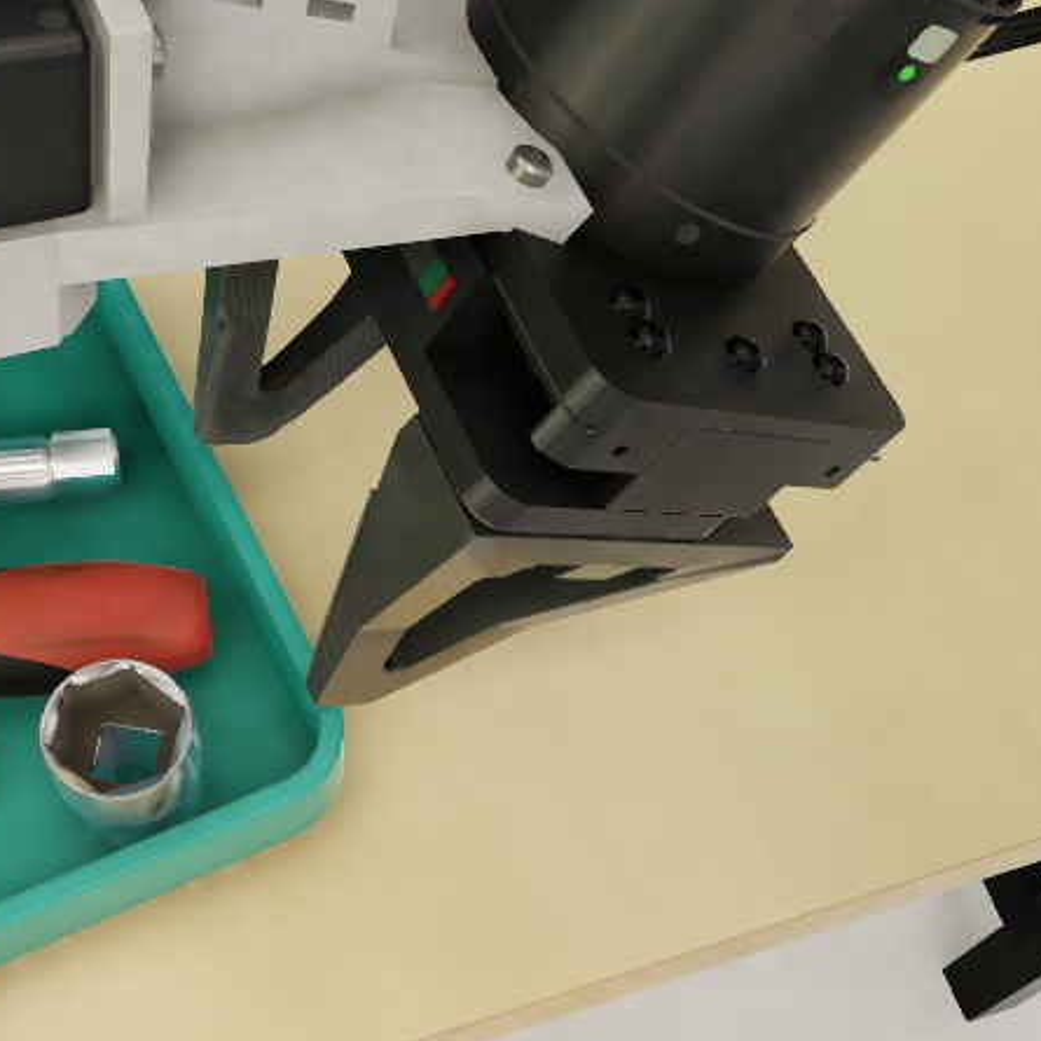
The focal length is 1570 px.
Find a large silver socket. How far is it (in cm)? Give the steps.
Position in the image: (120, 705)
Edges: (53, 779), (194, 719)
Span in the image = sqrt((194 - 53)**2 + (779 - 719)**2) = 153 px
Actual span ~ 3.0 cm
Depth = focal length * actual span / span in the image = 1570 * 3.0 / 153 = 30.8 cm
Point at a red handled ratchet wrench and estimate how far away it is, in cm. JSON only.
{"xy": [94, 611], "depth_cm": 34.6}
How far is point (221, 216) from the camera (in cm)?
18.1
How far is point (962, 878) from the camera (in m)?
0.37
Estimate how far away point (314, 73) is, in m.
0.19
